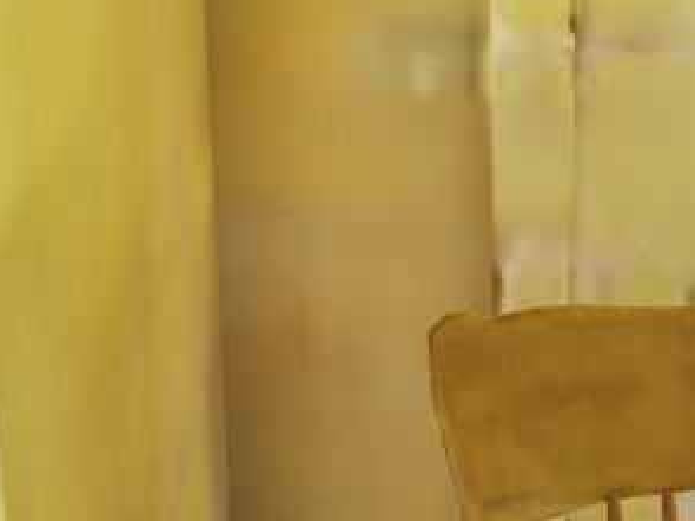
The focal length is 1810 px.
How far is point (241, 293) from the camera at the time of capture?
91.51 inches

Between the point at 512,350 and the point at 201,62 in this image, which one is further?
the point at 201,62

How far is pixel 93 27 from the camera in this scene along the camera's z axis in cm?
154.9

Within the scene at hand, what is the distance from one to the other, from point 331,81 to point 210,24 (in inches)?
6.16

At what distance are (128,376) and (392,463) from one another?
0.751 metres

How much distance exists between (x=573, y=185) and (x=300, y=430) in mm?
491

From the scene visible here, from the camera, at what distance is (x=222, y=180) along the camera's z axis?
2.272 metres

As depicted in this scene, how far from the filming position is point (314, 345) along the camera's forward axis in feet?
7.689

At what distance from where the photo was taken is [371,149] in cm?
224.6

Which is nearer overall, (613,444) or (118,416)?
(613,444)

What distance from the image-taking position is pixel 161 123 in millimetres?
1890

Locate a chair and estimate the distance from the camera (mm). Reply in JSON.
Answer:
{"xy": [693, 371], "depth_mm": 1371}

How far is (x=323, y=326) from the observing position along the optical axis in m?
2.334

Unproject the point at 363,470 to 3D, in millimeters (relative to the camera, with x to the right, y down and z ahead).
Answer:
(22, 278, 2404)

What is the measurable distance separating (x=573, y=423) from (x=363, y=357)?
100.6cm

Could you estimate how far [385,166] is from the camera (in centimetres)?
225.2

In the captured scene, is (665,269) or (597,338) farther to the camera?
(665,269)

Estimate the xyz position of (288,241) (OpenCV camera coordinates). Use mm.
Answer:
(-73, -23, 2295)
